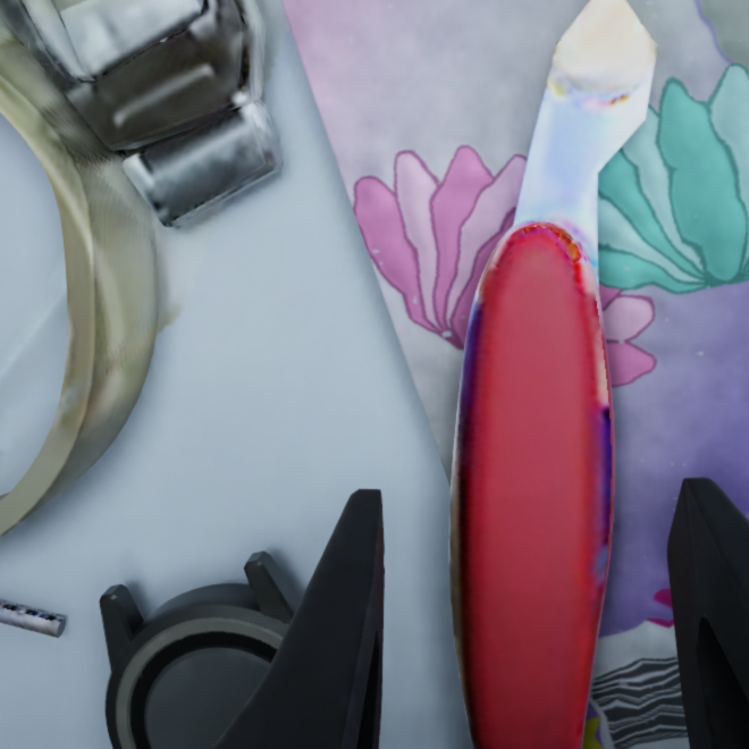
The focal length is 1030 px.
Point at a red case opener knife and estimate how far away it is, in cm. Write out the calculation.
Location: (516, 361)
Edges: (463, 355), (609, 369)
Size in the image = sqrt((609 - 463)^2 + (369 - 355)^2) = 147 px
Physical size ≈ 1.9 cm
Depth = focal length * physical size / size in the image = 1030 * 1.9 / 147 = 13.3 cm
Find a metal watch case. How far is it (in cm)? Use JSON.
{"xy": [161, 35], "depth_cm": 14.7}
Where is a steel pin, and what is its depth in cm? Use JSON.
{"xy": [1, 611], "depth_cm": 16.8}
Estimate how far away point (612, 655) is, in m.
0.15
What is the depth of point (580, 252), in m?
0.13
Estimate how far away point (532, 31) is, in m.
0.14
